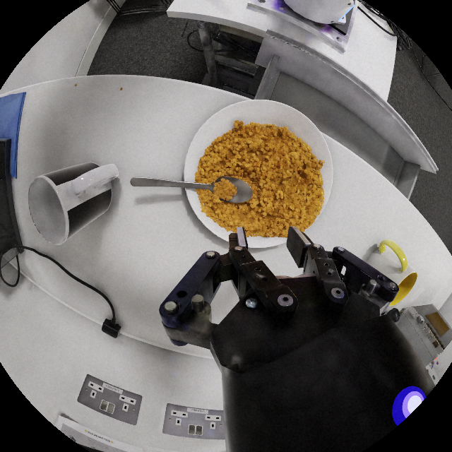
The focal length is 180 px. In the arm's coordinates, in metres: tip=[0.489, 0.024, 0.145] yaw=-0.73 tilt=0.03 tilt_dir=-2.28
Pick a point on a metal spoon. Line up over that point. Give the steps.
Metal spoon: at (163, 183)
Going straight down, the gripper lands at: (255, 211)
Gap right in the image: about -0.110 m
Gap up in the image: about 0.041 m
Image right, in the arm's axes = (cos(yaw), sin(yaw)) = (cos(-0.73), sin(-0.73)) = (0.745, -0.667)
Image up, in the arm's axes = (-sin(yaw), cos(yaw)) = (0.667, 0.745)
Move = gap right * image right + gap up * image up = -0.110 * (0.745, -0.667) + 0.041 * (0.667, 0.745) = (-0.055, 0.104) m
New position = tip + move = (0.489, 0.024) + (-0.055, 0.104) = (0.434, 0.128) m
Distance to move = sqrt((-0.055)^2 + 0.104^2) = 0.118 m
Lined up before the move (within 0.02 m)? 0.118 >= 0.02, so no
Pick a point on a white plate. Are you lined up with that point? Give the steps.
White plate: at (301, 207)
Going straight down, the gripper lands at: (255, 211)
Gap right in the image: about 0.059 m
Gap up in the image: about 0.009 m
Image right, in the arm's axes = (cos(yaw), sin(yaw)) = (cos(-0.73), sin(-0.73)) = (0.745, -0.667)
Image up, in the arm's axes = (-sin(yaw), cos(yaw)) = (0.667, 0.745)
Move = gap right * image right + gap up * image up = 0.059 * (0.745, -0.667) + 0.009 * (0.667, 0.745) = (0.050, -0.033) m
New position = tip + move = (0.489, 0.024) + (0.050, -0.033) = (0.539, -0.009) m
Distance to move = sqrt(0.050^2 + (-0.033)^2) = 0.060 m
Lined up (within 0.02 m)? 0.060 >= 0.02, so no
